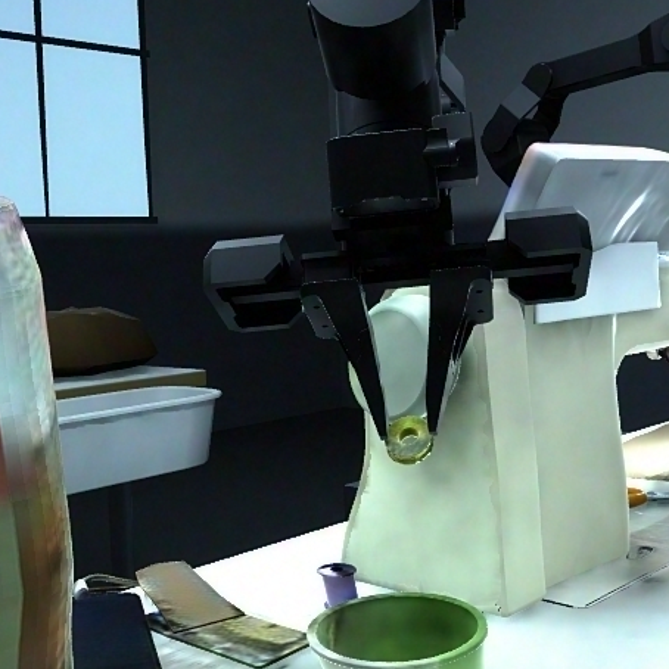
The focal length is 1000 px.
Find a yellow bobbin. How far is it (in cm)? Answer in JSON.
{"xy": [417, 428], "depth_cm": 47.1}
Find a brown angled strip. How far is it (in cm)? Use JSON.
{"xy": [258, 634], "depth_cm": 59.5}
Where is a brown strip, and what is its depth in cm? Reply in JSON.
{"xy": [183, 606], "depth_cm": 64.5}
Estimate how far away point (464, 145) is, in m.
0.445
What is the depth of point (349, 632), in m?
0.482
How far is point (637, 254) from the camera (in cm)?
75.2
